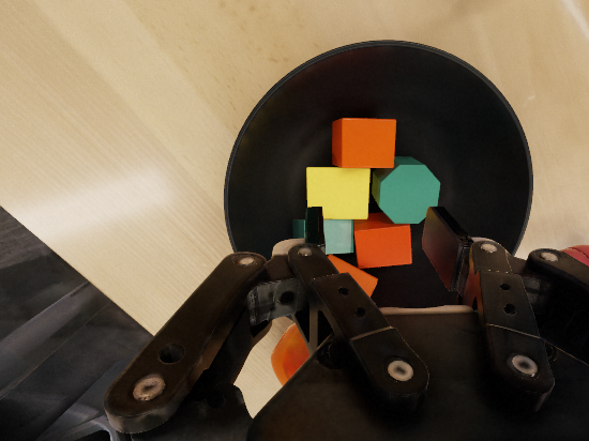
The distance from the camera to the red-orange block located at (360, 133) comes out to 19.9 cm.
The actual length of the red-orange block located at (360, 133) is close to 4.1 cm.
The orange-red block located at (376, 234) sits 22.3 cm from the camera.
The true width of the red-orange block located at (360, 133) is 2.7 cm.
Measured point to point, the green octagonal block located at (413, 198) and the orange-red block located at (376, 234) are 3.3 cm apart.
